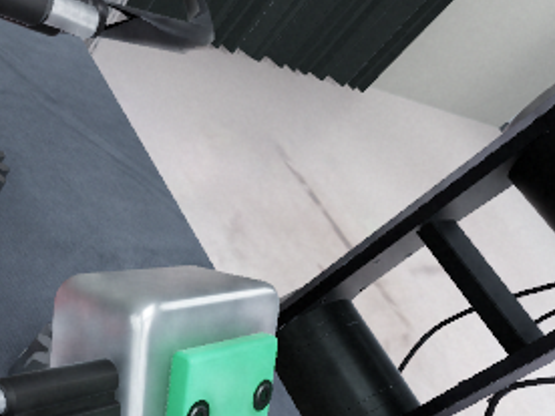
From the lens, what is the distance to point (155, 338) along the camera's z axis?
0.330 ft

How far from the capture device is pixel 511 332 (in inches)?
22.09

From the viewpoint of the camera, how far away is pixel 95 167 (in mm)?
341

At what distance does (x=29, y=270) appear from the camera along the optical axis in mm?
258

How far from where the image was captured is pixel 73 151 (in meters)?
0.34

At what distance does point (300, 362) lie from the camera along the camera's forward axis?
0.63 metres

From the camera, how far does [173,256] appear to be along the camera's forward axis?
336mm

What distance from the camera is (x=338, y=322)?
64.7 cm

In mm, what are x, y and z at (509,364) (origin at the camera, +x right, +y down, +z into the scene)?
(180, 128, 546)

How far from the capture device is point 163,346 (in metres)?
0.10

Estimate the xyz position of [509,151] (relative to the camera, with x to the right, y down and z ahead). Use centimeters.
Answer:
(17.6, -4.0, 57.0)

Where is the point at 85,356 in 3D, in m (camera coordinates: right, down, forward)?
(-0.033, 0.026, 0.104)
